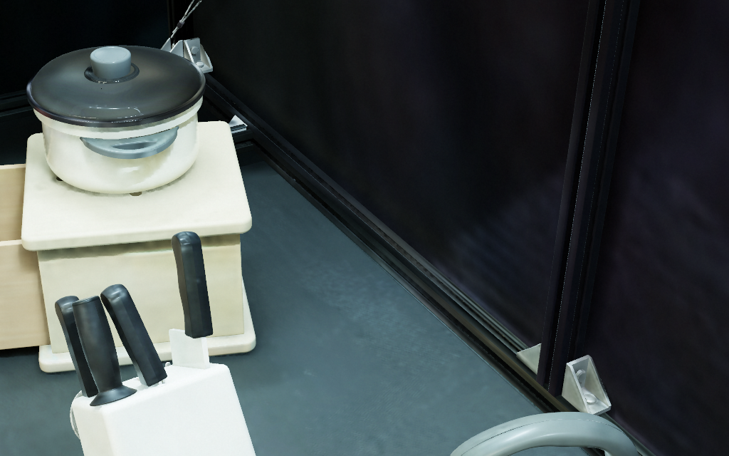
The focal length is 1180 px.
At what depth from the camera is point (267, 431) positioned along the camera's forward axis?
0.774 m

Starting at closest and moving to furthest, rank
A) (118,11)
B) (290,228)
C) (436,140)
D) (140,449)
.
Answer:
1. (140,449)
2. (436,140)
3. (290,228)
4. (118,11)

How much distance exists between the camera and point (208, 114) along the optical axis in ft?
3.822

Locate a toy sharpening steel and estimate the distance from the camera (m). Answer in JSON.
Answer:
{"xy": [107, 380], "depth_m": 0.593}

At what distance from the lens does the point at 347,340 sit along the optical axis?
0.860 meters

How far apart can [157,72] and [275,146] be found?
0.269m

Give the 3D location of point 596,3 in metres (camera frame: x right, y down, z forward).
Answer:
(0.128, -0.123, 0.648)

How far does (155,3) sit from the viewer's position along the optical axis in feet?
3.889

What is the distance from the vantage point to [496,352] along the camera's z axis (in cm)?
83.0

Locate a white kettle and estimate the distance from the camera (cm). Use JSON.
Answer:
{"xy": [618, 442], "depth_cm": 60.6}

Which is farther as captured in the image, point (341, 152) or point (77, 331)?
point (341, 152)

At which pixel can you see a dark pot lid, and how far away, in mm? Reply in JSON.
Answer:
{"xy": [71, 91], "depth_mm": 781}

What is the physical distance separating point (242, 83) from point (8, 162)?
9.15 inches

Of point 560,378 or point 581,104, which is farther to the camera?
point 560,378

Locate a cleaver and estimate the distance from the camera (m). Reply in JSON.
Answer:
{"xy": [193, 291], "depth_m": 0.614}

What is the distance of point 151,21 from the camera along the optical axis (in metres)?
1.193

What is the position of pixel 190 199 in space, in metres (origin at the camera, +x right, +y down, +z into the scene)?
(-0.119, -0.019, 0.805)

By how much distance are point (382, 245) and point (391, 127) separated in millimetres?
93

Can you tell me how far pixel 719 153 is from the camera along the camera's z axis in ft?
2.069

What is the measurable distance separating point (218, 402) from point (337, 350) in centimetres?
24.6

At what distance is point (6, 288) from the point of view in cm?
79.5

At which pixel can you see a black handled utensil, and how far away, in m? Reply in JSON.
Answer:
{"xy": [125, 320], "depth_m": 0.599}
